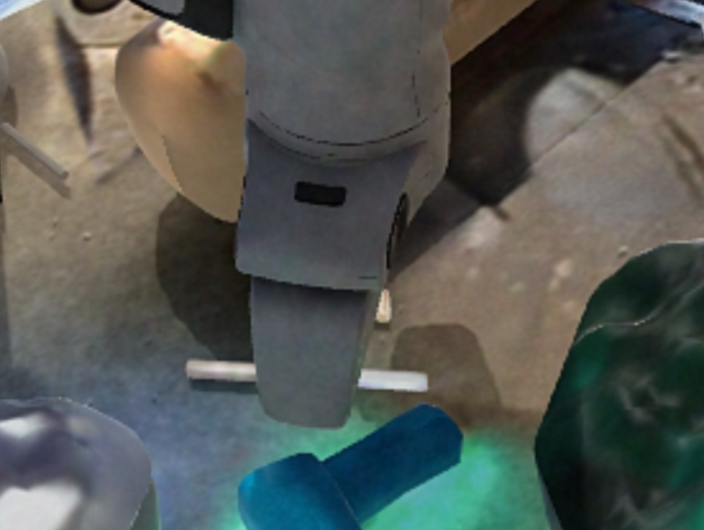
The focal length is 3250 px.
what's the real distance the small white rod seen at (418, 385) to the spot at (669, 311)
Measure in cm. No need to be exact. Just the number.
17
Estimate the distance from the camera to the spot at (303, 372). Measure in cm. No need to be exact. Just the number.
137
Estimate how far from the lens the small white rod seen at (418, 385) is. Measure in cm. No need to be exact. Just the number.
150
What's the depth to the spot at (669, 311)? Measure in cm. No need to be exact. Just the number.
138
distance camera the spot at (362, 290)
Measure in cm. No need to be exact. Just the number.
136
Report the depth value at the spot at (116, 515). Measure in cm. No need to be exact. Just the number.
138
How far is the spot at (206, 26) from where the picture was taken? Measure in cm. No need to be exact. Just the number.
135
